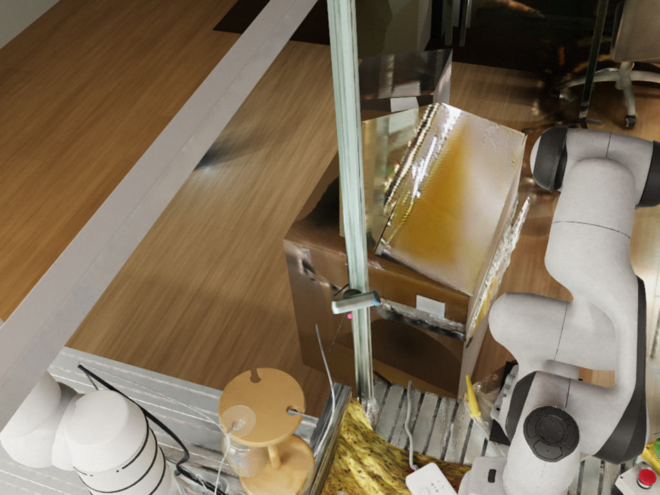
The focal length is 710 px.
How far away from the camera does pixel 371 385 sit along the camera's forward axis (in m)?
1.599

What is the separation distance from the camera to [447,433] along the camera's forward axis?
1581 mm

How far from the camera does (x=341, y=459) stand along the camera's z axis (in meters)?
1.528

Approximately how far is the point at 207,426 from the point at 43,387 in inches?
20.04

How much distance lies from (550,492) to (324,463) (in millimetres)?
648

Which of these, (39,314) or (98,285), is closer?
(39,314)

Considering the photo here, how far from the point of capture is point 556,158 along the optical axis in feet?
3.565

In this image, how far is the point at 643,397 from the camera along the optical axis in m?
0.961

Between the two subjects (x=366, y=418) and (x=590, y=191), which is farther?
(x=366, y=418)

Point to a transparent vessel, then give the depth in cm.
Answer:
[234,452], 126.6 cm

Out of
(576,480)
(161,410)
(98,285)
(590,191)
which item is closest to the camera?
(98,285)

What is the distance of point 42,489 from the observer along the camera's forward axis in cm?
146.3

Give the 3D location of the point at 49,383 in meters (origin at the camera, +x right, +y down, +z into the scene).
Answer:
(-0.438, 0.212, 1.114)

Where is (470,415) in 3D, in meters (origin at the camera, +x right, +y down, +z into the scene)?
(0.310, 0.371, 1.578)

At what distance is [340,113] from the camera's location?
3.562 feet

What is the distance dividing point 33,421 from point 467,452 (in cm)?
88.8

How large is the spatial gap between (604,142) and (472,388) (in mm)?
712

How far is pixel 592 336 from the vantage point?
1.229 m
